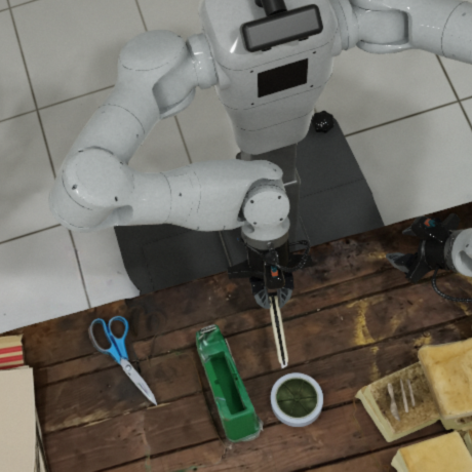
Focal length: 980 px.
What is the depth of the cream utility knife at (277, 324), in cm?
180.5
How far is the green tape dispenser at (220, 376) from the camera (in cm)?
184.8
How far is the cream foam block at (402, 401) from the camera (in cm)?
171.5
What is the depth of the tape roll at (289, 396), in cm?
183.3
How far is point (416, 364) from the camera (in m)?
1.763
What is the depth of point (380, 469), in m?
1.797
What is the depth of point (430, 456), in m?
1.654
